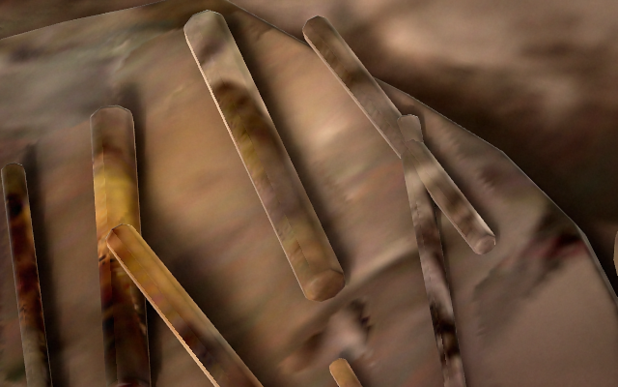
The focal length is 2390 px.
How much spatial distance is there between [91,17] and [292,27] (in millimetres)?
60

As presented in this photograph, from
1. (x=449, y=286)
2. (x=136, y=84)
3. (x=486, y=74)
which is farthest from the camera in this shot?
(x=136, y=84)

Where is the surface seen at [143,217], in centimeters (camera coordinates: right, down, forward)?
(-4.2, 0.6, 61.1)

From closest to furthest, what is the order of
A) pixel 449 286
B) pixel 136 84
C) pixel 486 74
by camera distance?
1. pixel 449 286
2. pixel 486 74
3. pixel 136 84

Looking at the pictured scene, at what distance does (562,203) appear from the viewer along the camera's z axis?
56.2cm

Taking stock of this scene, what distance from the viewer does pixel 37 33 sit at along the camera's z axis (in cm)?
66.2

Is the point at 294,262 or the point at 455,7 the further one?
the point at 455,7

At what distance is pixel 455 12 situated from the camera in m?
0.605

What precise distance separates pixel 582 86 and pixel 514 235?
4.6 cm

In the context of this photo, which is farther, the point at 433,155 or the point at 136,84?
the point at 136,84

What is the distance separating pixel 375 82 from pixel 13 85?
0.118 metres

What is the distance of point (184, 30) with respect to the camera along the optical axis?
62.0 cm

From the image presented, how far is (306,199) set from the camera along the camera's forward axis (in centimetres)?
57.9

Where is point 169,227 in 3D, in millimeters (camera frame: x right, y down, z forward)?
(-35, 9, 604)

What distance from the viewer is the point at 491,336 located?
542mm

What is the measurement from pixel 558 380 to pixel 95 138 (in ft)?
0.501

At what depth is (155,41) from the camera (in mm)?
638

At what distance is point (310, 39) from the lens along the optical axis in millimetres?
605

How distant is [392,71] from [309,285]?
7.2cm

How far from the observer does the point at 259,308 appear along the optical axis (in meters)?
0.578

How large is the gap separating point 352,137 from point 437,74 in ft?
0.094

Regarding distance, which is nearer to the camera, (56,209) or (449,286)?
(449,286)

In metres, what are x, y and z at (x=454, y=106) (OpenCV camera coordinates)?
(0.036, -0.021, 0.591)
